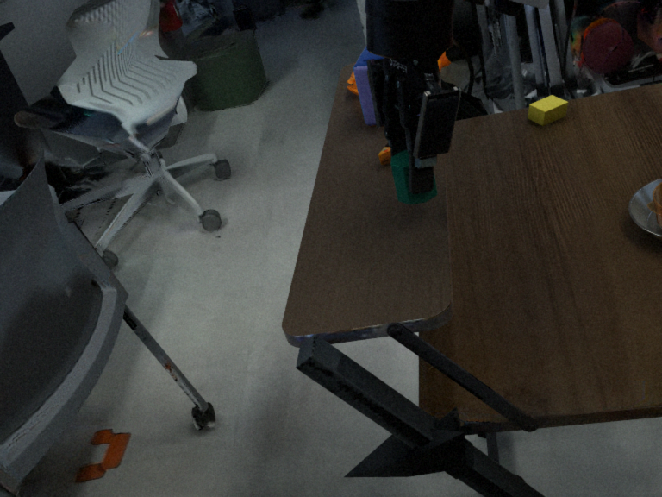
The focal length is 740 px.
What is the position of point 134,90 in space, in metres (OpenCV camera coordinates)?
(-0.583, -0.468, 2.205)

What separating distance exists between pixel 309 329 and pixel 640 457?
1041 mm

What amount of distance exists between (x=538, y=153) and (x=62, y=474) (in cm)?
135.4

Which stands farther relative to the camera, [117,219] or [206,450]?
[117,219]

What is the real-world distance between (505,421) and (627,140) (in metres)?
0.516

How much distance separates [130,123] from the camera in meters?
2.171

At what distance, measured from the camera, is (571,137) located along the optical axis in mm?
1050

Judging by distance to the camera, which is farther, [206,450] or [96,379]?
[206,450]

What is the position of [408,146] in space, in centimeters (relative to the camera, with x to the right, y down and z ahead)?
(6.8, -9.0, 65.7)

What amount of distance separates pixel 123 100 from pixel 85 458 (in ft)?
3.282

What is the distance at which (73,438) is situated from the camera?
185.9 cm

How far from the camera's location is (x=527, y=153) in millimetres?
1045

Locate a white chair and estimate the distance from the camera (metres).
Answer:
(101, 87), 2.252 metres

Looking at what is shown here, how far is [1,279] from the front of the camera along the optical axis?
1.159 metres

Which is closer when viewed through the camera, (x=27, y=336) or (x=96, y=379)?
(x=27, y=336)

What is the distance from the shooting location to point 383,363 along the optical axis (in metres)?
1.804

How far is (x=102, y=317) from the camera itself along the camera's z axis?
1.410m

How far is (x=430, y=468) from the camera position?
2.154ft
